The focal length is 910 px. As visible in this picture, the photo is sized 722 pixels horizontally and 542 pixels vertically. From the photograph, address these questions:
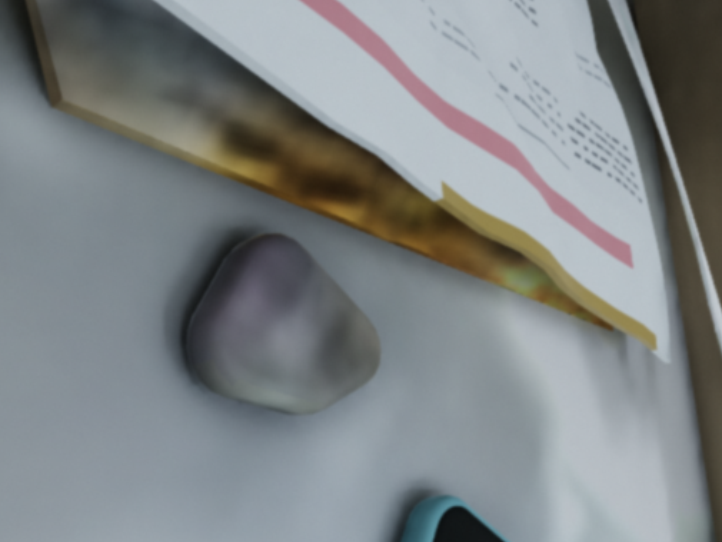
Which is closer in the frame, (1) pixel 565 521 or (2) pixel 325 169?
(2) pixel 325 169

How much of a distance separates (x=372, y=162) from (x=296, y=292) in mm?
44

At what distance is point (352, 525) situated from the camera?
0.20 metres

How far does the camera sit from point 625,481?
11.63 inches

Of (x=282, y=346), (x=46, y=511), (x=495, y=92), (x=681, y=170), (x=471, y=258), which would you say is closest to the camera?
(x=46, y=511)

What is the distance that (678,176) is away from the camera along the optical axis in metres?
0.29

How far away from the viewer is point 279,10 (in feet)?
0.46

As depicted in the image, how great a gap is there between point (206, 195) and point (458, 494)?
0.328 feet

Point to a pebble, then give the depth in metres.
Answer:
(263, 339), 0.182 metres

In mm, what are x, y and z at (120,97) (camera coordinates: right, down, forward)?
(-46, -33, 176)

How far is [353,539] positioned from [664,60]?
0.873 feet

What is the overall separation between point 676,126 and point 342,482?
23.9cm

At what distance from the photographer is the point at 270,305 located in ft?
0.61

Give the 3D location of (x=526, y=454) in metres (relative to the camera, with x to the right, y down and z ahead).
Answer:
(0.047, 0.052, 0.259)

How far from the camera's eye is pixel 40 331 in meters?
0.16

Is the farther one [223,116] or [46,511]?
[223,116]

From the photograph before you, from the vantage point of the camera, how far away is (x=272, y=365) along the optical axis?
18.2 cm

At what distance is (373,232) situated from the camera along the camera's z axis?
0.23 meters
